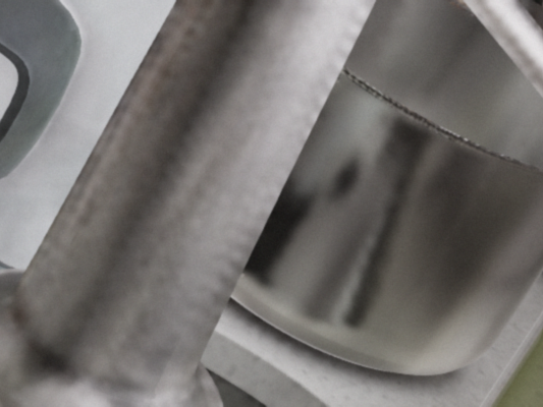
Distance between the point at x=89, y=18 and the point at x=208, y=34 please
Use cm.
28.5 centimetres

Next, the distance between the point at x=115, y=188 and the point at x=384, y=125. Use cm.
46.0 centimetres

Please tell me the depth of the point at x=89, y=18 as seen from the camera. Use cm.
62.2 centimetres

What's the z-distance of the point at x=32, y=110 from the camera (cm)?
61.9 centimetres

